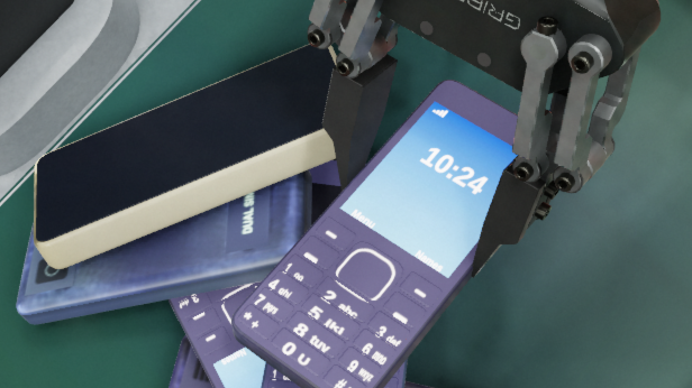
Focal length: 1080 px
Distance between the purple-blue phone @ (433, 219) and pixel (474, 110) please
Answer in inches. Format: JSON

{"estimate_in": 2.0}

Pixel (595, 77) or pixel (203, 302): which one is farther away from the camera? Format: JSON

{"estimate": "pixel (203, 302)"}

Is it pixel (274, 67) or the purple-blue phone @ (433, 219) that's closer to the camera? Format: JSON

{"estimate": "purple-blue phone @ (433, 219)"}

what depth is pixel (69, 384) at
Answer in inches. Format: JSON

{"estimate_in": 18.7}

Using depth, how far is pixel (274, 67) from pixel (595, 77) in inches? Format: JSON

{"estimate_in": 8.5}

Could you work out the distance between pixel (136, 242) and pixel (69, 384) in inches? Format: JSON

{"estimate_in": 3.0}

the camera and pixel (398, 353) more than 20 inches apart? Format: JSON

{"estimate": false}

